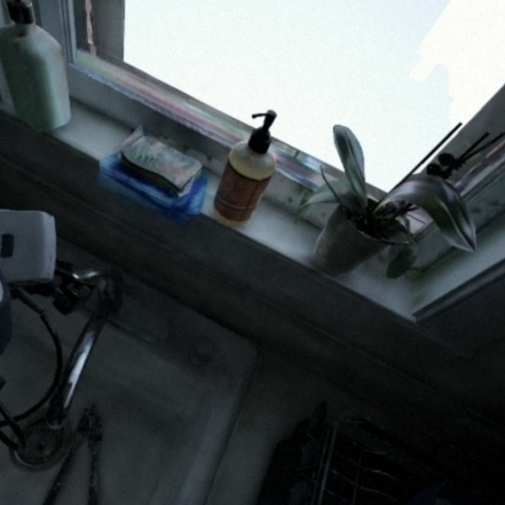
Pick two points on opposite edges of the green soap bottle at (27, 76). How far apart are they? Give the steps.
Actual size ≈ 9.6 cm
Endpoints: (5, 83), (65, 66)
Apparent size = √((65 − 5)² + (83 − 66)²) = 62 px
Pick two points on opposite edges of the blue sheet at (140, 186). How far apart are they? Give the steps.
Actual size ≈ 16.9 cm
Endpoints: (97, 178), (203, 199)
Apparent size = √((203 − 97)² + (199 − 178)²) = 108 px
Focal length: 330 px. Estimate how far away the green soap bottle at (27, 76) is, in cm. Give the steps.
Depth = focal length × actual size ÷ apparent size = 330 × 9.6 ÷ 62 = 51.1 cm
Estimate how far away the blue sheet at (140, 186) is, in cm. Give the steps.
Depth = focal length × actual size ÷ apparent size = 330 × 16.9 ÷ 108 = 51.6 cm
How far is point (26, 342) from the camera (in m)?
0.769
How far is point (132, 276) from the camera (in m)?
0.730
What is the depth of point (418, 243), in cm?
52.1
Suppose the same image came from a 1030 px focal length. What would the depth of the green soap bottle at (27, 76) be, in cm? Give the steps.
Depth = focal length × actual size ÷ apparent size = 1030 × 9.6 ÷ 62 = 159.5 cm
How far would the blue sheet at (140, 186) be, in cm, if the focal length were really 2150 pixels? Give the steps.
Depth = focal length × actual size ÷ apparent size = 2150 × 16.9 ÷ 108 = 336.4 cm
